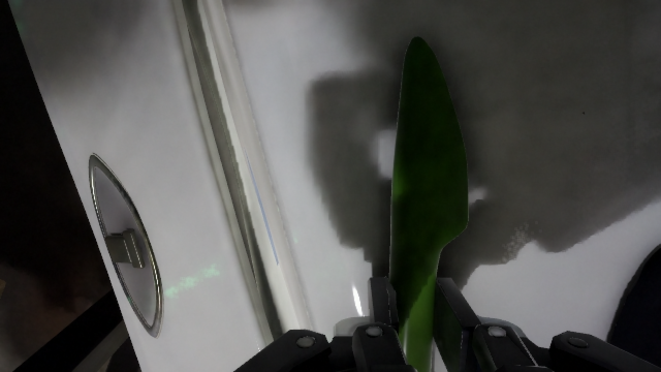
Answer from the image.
Verify: pixel 255,121 has smaller depth from the camera than the green plastic utensil located at 434,209.
[A] No
[B] Yes
Answer: A
From where this photo was taken, how far away is pixel 647,174?
[A] 16.1 centimeters
[B] 8.0 centimeters
Answer: A
Which of these is closer to the viewer: pixel 205,183 or pixel 523,134?
[A] pixel 523,134
[B] pixel 205,183
Answer: A
